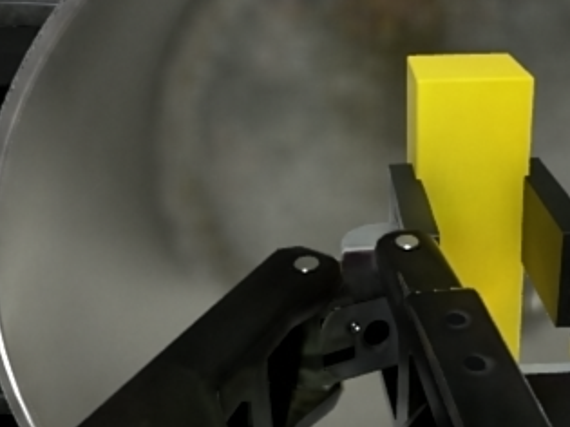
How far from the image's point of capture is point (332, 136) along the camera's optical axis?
22.6cm

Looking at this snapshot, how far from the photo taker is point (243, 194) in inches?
9.34

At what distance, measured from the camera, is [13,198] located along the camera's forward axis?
143 millimetres

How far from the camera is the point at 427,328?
0.313 feet

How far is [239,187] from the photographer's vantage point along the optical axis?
9.30 inches

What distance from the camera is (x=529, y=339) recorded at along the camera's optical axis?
24.3 centimetres

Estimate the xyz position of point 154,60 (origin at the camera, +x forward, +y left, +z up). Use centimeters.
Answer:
(20.0, 3.8, 4.5)

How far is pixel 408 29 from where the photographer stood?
209mm

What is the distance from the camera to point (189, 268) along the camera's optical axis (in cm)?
23.6

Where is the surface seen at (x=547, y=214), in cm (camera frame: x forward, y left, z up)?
(13.8, -5.4, 0.0)

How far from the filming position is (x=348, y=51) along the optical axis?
0.21 m
